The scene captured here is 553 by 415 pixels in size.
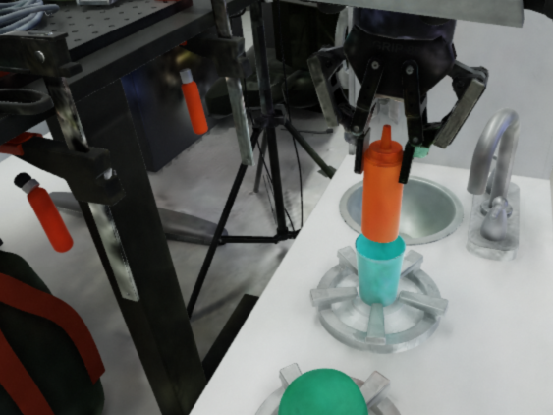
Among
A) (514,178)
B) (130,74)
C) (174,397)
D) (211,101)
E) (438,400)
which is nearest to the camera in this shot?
(438,400)

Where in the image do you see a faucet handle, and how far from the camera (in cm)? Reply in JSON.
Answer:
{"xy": [493, 223], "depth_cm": 55.1}

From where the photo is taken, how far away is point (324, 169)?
112.9 centimetres

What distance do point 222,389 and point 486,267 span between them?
31.9cm

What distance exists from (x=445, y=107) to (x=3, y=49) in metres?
0.542

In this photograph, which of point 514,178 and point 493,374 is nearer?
point 493,374

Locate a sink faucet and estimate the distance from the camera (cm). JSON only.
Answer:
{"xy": [503, 123], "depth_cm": 48.9}

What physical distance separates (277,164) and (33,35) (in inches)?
31.61

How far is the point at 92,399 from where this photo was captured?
0.908 m

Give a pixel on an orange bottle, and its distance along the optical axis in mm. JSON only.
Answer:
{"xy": [386, 207], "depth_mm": 426}

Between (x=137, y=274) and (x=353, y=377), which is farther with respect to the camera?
(x=137, y=274)

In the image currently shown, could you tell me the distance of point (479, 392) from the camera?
420 mm

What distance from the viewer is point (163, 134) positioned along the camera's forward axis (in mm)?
1697

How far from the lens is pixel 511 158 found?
55.4 centimetres

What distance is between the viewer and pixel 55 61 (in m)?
0.357

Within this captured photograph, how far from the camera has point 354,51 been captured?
0.371 m

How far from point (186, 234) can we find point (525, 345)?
103.2 centimetres

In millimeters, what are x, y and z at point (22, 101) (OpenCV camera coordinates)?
(-190, -79, 377)

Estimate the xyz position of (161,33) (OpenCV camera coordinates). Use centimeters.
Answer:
(-11.7, -17.8, 50.9)

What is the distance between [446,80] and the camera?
26.13 inches
